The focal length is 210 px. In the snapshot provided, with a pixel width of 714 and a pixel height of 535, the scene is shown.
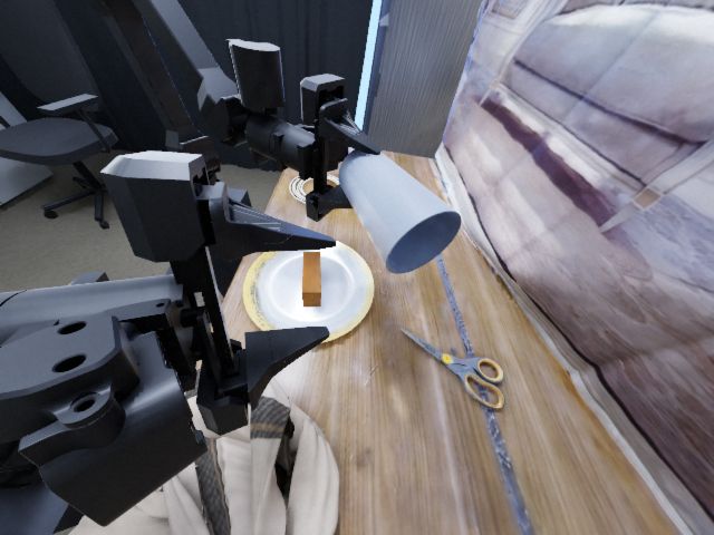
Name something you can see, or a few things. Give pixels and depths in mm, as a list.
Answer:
- scissors (462,367): 383 mm
- orange brick block (314,275): 401 mm

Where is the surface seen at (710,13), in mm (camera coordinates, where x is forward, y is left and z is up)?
(297, -489, 352)

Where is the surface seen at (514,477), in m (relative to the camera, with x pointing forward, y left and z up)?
(0.305, -0.224, -0.298)

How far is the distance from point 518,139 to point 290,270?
0.673 m

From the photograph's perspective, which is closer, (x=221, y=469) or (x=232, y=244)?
(x=232, y=244)

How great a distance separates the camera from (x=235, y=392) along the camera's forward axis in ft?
0.513

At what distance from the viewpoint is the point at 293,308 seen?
0.412 metres

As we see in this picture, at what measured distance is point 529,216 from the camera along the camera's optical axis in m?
0.470

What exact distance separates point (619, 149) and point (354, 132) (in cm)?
42.6

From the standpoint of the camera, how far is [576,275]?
0.354 meters

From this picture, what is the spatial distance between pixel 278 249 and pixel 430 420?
359 mm

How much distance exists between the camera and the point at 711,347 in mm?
237

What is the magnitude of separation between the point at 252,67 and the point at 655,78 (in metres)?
0.594

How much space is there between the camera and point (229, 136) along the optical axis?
0.333m

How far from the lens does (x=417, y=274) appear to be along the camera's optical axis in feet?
1.680

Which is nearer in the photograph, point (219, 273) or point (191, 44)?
point (191, 44)

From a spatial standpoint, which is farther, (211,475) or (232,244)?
(211,475)

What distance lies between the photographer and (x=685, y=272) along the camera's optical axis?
246mm
